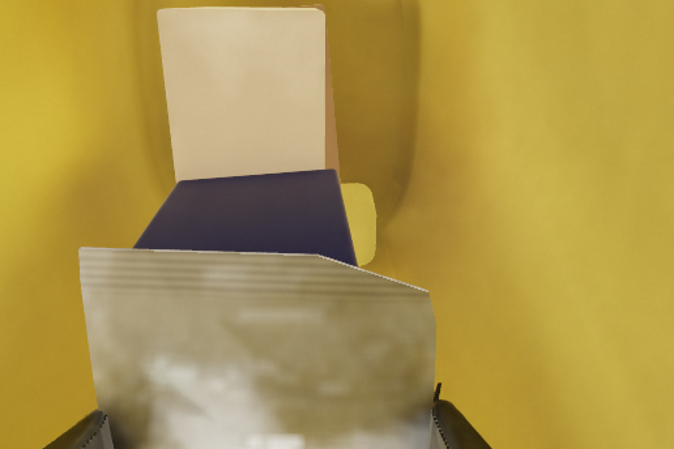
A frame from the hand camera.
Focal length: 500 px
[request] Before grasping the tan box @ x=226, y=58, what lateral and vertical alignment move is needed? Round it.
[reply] left 3 cm / up 5 cm
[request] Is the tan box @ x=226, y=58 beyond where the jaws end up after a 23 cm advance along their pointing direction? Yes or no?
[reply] no
